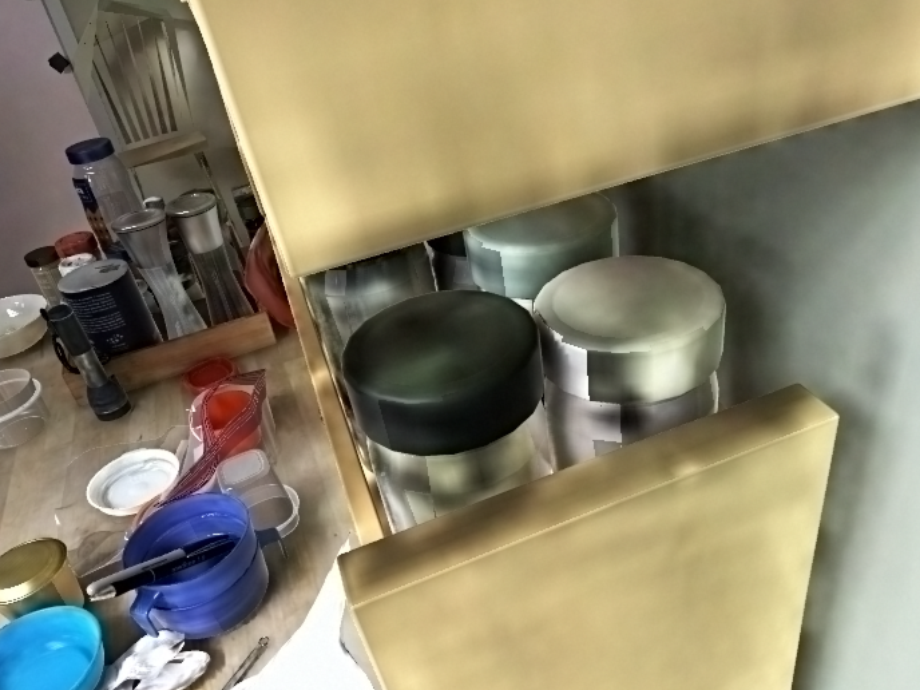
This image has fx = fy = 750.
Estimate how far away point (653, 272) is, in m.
0.168
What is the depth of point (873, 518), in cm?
17.5
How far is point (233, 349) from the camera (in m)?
1.017
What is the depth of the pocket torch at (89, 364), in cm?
89.5
